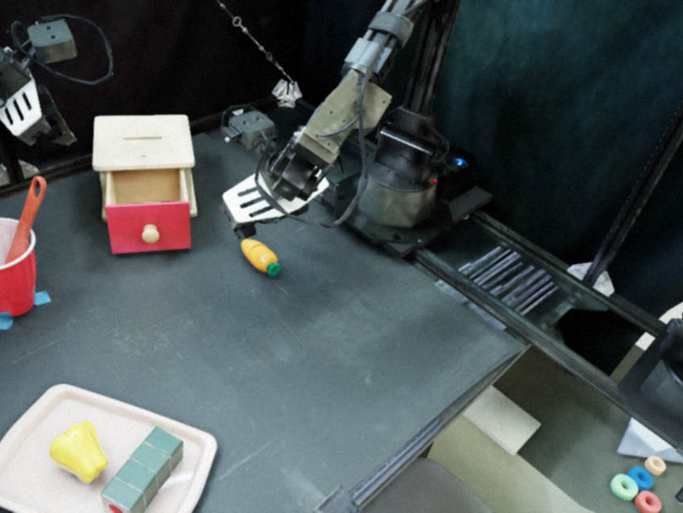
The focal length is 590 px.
<question>How much distance separates the camera from the orange-red utensil at 14,251, in inches?</question>
<answer>29.7 in</answer>
<question>Where along the depth axis is the dark green block at 148,483, counting from the camera, in inches?</question>
<answer>23.7 in</answer>
<question>what is distance of the spot at pixel 657,287 to the camera
Use inches.</question>
<answer>37.5 in</answer>
<question>Which has more distance from the camera: the wooden box at 130,145 or the yellow toy bell pepper at 88,460?</question>
<answer>the wooden box</answer>
<question>How far apart, point to point, are the orange-red utensil at 14,251 and the yellow toy bell pepper at 88,460, in inches?</question>
<answer>12.1 in</answer>
<question>Distance of the dark green block at 148,483 relative to the spot at pixel 461,392, in inches?</question>
<answer>16.2 in</answer>
<question>If you stretched a string from the wooden box at 130,145 straight to the spot at pixel 0,371, how long would it be, in inches?</question>
<answer>15.4 in</answer>
<question>What's the camera's distance to the spot at pixel 461,392, in inches?</question>
<answer>31.4 in</answer>
